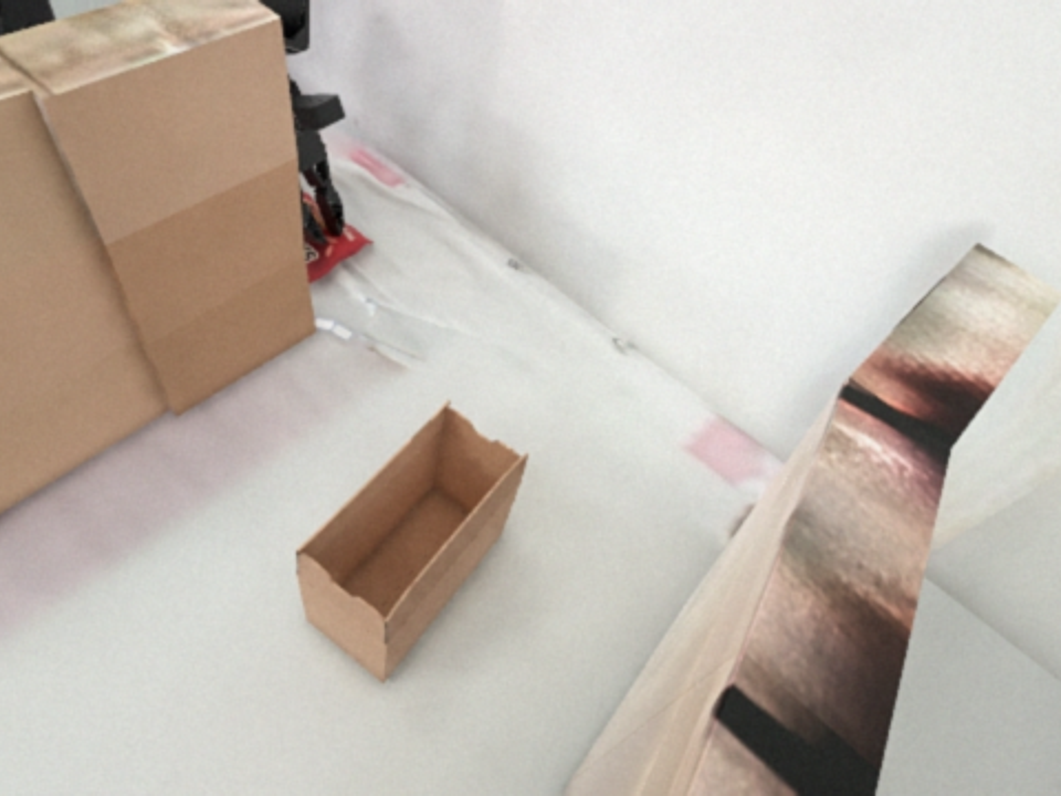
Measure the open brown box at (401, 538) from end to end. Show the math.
Real size ≈ 25.3 cm
Endpoints: (324, 635), (483, 437)
Size in pixels = √((483 − 324)² + (635 − 437)²) = 254 px
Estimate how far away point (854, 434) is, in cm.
44.8
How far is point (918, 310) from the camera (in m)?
0.529
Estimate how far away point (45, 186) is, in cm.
54.5
